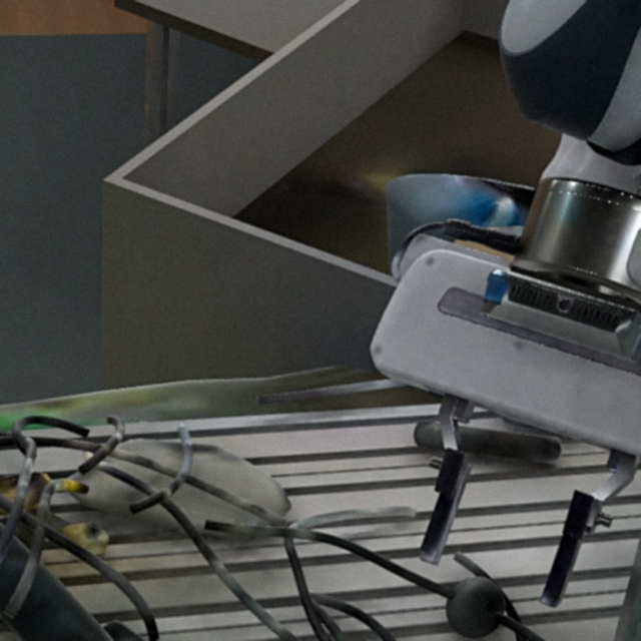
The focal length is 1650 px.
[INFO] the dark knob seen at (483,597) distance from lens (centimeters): 87
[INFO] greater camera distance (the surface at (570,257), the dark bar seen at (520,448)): dark bar seen at (520,448)
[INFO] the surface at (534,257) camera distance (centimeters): 86
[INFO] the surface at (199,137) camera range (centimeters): 138
